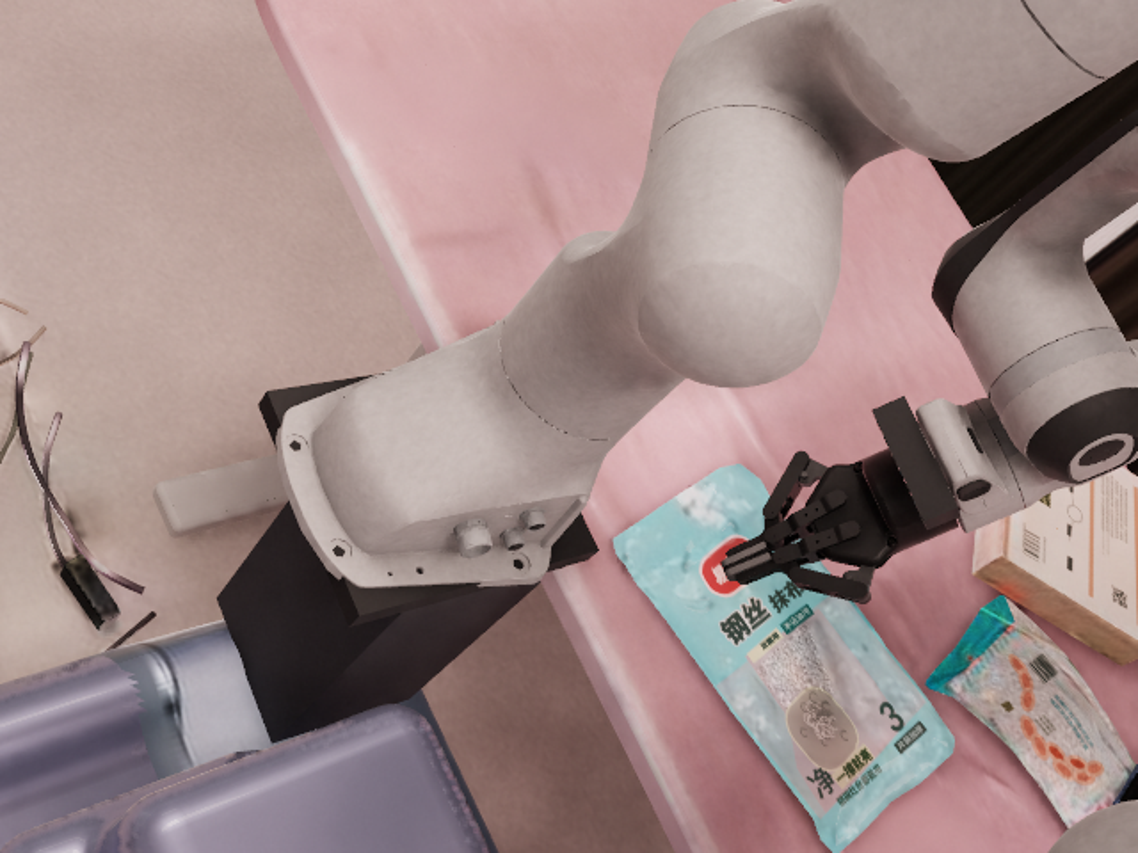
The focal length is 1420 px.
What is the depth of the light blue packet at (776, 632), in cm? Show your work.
True size ~ 28.2 cm
Edge pixels: (677, 495), (895, 798)
Size in the image = sqrt((895 - 677)**2 + (798 - 495)**2) = 373 px
Distance from the camera = focal length * true size / size in the image = 1420 * 28.2 / 373 = 107.4 cm
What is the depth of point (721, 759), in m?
1.014
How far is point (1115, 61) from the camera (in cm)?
63.6
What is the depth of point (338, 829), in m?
0.817
